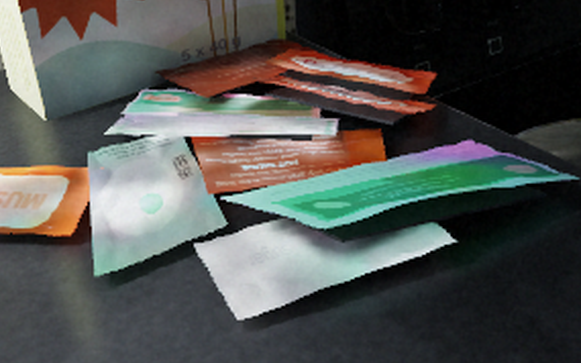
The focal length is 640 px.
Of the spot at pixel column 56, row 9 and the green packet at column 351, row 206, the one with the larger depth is the spot at pixel column 56, row 9.
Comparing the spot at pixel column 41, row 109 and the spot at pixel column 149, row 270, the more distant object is the spot at pixel column 41, row 109.
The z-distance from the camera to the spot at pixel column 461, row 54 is 0.475 m.
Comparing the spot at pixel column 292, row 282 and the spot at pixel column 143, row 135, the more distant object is the spot at pixel column 143, row 135.
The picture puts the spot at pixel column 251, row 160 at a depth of 0.232 m.
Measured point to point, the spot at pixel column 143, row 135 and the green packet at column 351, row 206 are 0.105 m apart.
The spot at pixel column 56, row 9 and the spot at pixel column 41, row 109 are 0.045 m apart.
